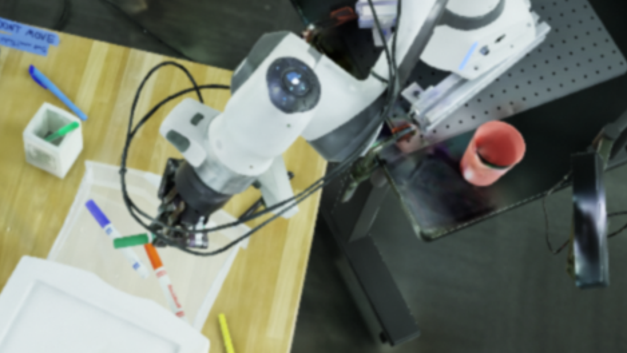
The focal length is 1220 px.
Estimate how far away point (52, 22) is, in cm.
297.7
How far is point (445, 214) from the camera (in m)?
2.008
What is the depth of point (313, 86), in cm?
136.7
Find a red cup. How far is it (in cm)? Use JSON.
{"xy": [503, 153], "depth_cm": 202.7}
